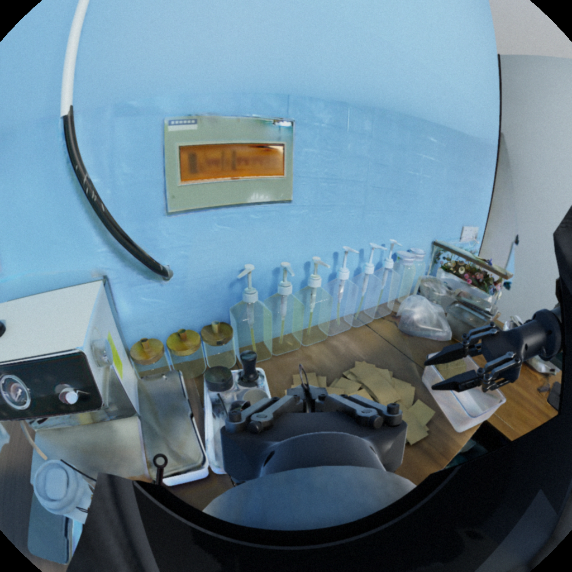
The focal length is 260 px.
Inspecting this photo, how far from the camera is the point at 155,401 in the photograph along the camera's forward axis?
1.549 ft

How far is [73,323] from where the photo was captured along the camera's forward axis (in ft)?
0.964

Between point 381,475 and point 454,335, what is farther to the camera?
point 454,335

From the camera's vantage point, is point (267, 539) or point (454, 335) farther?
point (454, 335)

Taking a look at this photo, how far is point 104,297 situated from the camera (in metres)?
0.424

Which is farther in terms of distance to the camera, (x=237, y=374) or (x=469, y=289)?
(x=469, y=289)

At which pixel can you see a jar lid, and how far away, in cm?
(151,347), 57.6 cm

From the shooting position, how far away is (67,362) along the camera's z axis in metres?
0.241

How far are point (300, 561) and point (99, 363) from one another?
396mm

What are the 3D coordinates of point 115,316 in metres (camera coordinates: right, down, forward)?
(-0.387, 0.069, 0.499)

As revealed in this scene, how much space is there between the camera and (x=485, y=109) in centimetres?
90.9

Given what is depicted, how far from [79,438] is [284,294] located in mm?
618

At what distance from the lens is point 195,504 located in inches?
13.19

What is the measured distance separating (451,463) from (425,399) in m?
0.377

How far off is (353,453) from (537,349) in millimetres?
342

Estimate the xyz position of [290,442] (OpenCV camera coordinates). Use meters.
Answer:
(0.002, 0.057, 0.083)

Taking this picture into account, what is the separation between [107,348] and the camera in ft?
1.007

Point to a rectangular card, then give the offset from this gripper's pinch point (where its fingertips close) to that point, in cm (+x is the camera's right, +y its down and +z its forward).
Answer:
(386, 396), offset (23.3, 18.3, 34.9)

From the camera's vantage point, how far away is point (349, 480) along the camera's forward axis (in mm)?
38
